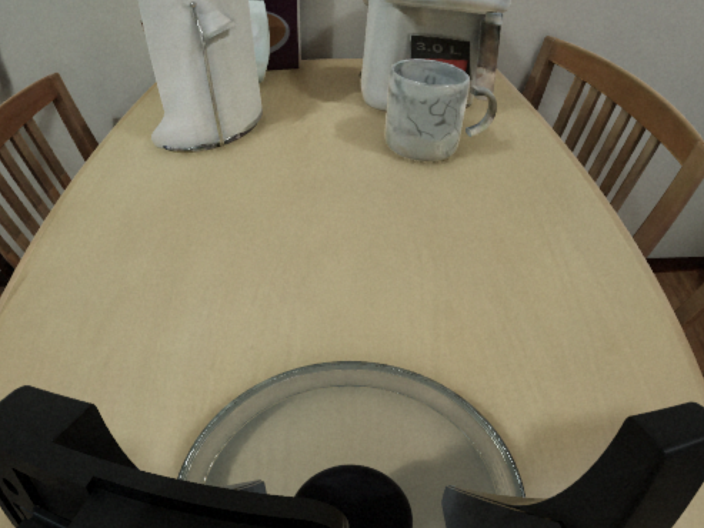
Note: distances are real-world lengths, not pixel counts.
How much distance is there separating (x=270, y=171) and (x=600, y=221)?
1.311 feet

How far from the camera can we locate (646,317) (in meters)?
0.293

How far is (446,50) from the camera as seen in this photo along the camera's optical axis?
468 mm

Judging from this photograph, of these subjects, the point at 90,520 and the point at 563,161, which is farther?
the point at 563,161

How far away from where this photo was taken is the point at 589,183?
1.420 ft

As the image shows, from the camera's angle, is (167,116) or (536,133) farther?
(536,133)

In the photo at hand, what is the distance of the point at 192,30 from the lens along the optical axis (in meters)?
0.349

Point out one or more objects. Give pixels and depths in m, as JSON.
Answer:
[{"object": "chair", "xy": [580, 59], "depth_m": 0.590}, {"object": "wire towel holder", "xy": [204, 147], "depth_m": 0.459}, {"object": "grey marbled mug", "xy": [420, 123], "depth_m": 0.399}]

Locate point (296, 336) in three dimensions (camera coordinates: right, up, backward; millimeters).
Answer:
(-43, -56, -287)

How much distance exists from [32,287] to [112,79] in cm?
62.5

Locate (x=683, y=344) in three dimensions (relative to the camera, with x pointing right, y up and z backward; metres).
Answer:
(0.332, -0.081, -0.269)

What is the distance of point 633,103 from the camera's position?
1.640 feet

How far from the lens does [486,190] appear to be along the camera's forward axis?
41.0 cm

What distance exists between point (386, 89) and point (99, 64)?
67.9 cm

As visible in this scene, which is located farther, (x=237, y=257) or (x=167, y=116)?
(x=167, y=116)

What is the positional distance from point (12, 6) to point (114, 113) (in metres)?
0.420

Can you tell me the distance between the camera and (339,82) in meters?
0.613

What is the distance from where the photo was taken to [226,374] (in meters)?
0.263
